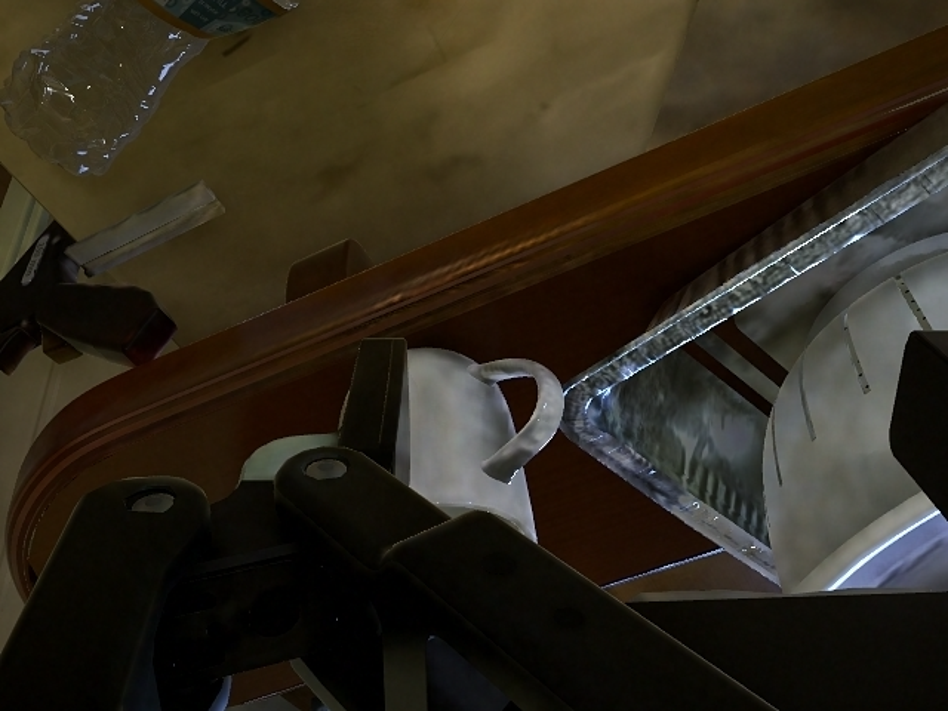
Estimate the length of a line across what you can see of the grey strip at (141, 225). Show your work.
Physical span ≈ 2.3 cm
Endpoints: (135, 213), (152, 247)
Span in the image = √((152 − 135)² + (247 − 213)²) = 38 px
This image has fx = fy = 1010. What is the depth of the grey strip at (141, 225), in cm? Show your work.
Depth = focal length × physical span / span in the image = 1010 × 2.3 / 38 = 61.1 cm
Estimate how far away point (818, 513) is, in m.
0.376
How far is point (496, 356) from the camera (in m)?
0.473
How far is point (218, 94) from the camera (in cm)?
53.8
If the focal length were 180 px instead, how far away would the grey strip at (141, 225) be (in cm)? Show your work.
Depth = focal length × physical span / span in the image = 180 × 2.3 / 38 = 10.9 cm
